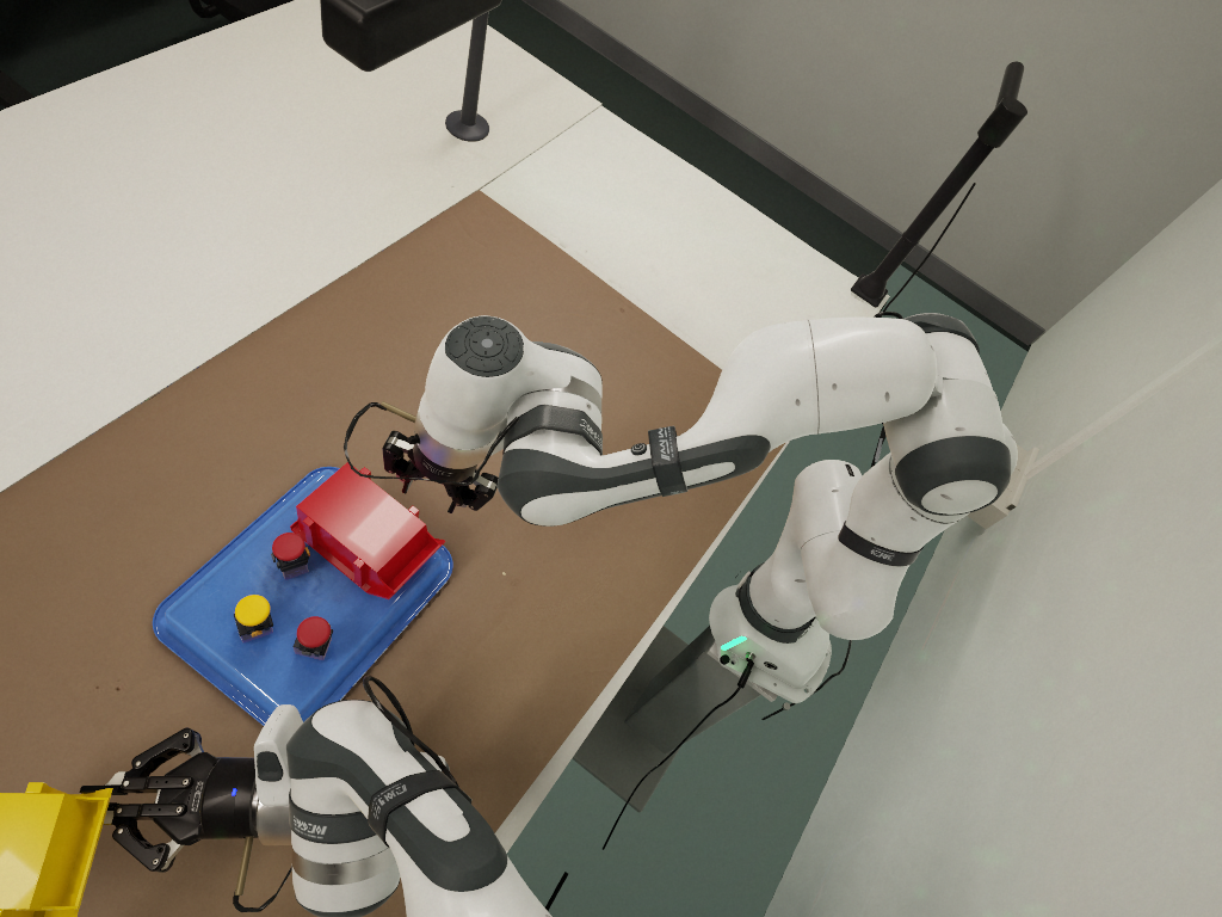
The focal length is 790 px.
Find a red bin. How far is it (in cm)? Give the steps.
Pixel: (364, 548)
Opposite edges: (316, 488), (416, 571)
Size in pixels = √((416 - 316)² + (571 - 488)²) = 130 px
Real size ≈ 17.3 cm
Distance = focal length · real size / size in pixels = 790 · 17.3 / 130 = 105.1 cm
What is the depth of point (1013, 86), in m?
1.392
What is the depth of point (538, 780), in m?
1.050
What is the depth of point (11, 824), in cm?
70.0
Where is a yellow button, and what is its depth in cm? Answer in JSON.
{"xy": [250, 619], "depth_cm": 96.2}
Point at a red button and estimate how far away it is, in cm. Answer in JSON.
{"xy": [310, 644], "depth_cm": 96.5}
